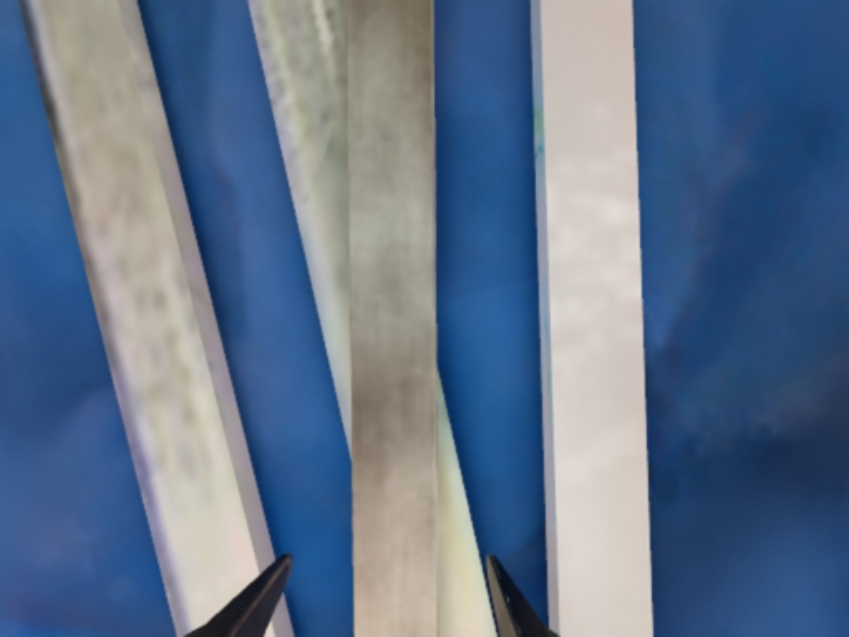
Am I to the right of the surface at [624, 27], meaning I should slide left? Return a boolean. false
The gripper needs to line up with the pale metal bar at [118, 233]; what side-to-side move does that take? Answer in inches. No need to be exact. left: 5 inches
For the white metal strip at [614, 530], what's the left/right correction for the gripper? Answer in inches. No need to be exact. right: 4 inches
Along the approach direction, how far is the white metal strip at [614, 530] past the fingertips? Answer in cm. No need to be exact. 3 centimeters
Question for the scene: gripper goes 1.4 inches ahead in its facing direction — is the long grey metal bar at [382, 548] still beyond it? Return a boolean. false
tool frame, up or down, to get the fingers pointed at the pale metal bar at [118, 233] up
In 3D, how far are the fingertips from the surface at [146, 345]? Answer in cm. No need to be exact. 15 centimeters
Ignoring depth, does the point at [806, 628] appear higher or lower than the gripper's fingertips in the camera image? lower
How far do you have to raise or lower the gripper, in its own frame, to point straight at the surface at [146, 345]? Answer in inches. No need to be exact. up: 3 inches
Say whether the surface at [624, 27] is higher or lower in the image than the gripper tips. higher
